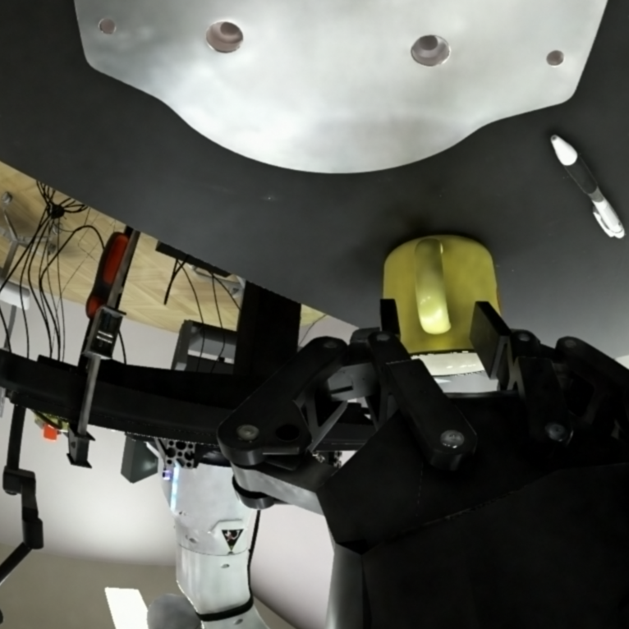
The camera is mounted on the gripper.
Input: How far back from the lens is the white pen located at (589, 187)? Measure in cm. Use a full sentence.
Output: Along the camera's viewing axis, the white pen located at (589, 187) is 14.6 cm out.
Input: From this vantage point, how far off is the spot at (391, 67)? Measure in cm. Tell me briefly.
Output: The spot at (391, 67) sits 9.9 cm from the camera.
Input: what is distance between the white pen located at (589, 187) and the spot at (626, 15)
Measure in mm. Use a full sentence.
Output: A string stretched from the white pen located at (589, 187) to the spot at (626, 15) would measure 103 mm.
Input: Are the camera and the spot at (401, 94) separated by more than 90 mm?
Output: yes
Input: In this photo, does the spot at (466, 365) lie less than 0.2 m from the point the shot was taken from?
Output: no
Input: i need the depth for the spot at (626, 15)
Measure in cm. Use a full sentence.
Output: The z-distance from the camera to the spot at (626, 15) is 6.0 cm.
